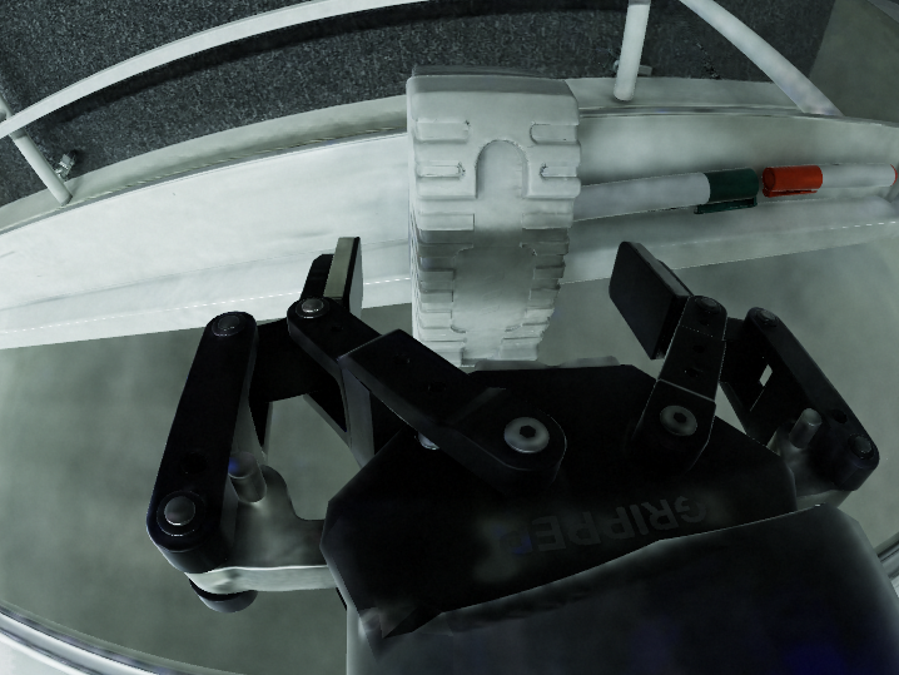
| finger-to-marker at pixel column 654, row 192 gap | 11.3 cm |
| the spot at column 674, row 175 left/right of gripper | right |
| lateral correction for the spot at column 291, row 479 | left |
| lateral and vertical gripper move to the spot at column 522, row 88 | 1.1 cm to the right, then 5.4 cm up |
| end effector approach offset of the spot at column 522, row 88 | 0.8 cm |
| the spot at column 291, row 479 vertical misalignment, end effector frame | 35.3 cm down |
